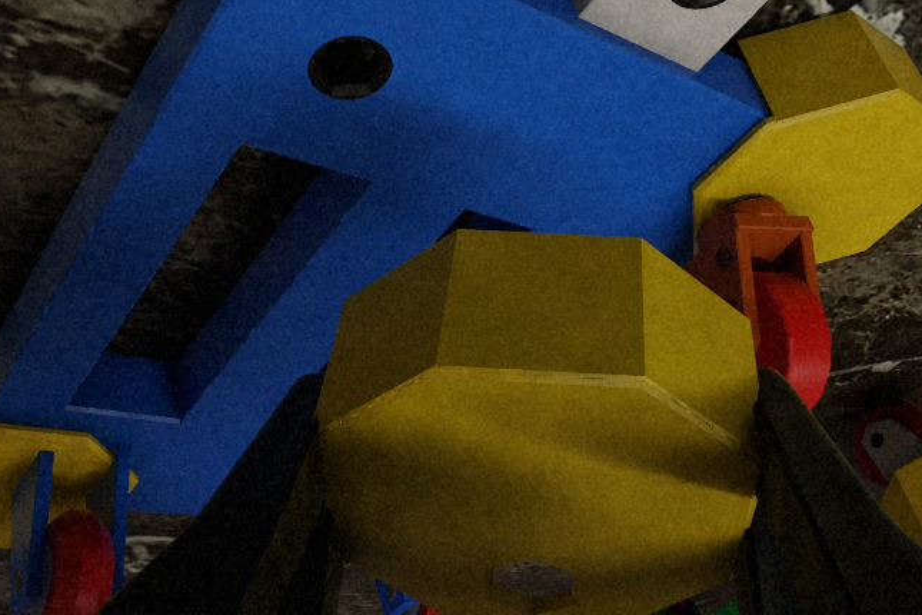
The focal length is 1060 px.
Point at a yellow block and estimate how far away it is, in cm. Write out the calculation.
Pixel: (438, 462)
Opposite edges: (313, 421), (754, 421)
Apparent span = 754 - 313 = 441 px
Real span ≈ 5.0 cm
Distance = focal length · real span / apparent span = 1060 · 5.0 / 441 = 12.0 cm
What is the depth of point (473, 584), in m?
0.139
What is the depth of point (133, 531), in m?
0.315
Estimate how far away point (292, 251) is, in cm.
20.4
